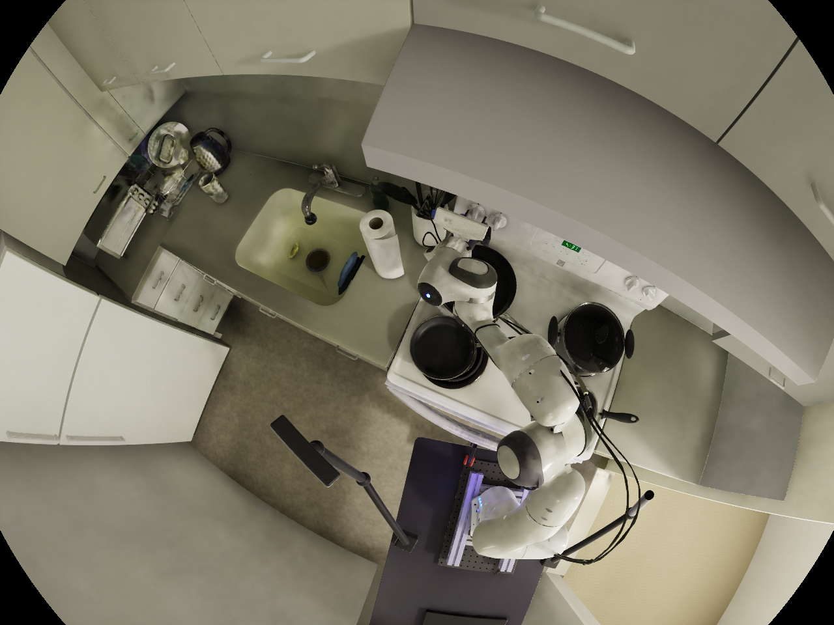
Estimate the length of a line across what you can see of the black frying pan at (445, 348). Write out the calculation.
Actual size ≈ 20.3 cm
Edges: (418, 325), (464, 370)
Apparent size = √((464 − 418)² + (370 − 325)²) = 64 px
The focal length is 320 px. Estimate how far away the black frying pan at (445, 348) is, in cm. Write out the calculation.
Distance = focal length × actual size / apparent size = 320 × 20.3 / 64 = 101.5 cm
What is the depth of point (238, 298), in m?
2.12
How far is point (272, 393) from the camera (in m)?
1.92
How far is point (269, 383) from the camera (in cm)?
194.1
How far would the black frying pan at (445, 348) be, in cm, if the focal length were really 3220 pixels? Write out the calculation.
Distance = focal length × actual size / apparent size = 3220 × 20.3 / 64 = 1021.3 cm
